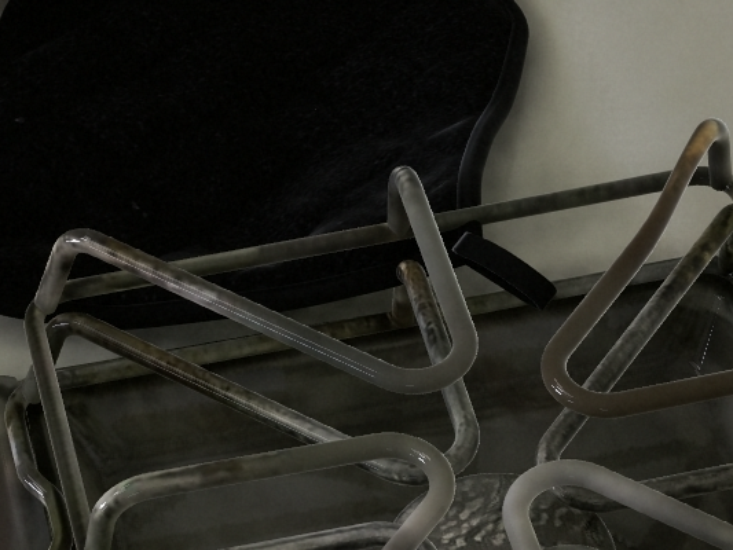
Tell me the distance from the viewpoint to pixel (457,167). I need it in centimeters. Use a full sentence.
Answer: The depth at pixel (457,167) is 100.8 cm.
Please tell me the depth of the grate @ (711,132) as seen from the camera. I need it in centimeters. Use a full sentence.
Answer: Looking through the camera, the grate @ (711,132) is about 95.6 cm away.
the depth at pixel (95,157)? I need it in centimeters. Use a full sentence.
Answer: The distance from the camera to pixel (95,157) comes out to 104.1 cm.
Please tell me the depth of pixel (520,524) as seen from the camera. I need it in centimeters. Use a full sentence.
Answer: The range from the camera to pixel (520,524) is 85.3 cm.
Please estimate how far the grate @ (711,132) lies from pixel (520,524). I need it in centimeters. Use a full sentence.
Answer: As the crow flies, the grate @ (711,132) to pixel (520,524) is 15.6 cm.
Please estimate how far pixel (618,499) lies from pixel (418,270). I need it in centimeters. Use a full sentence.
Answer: The 3D distance between pixel (618,499) and pixel (418,270) comes to 12.8 cm.
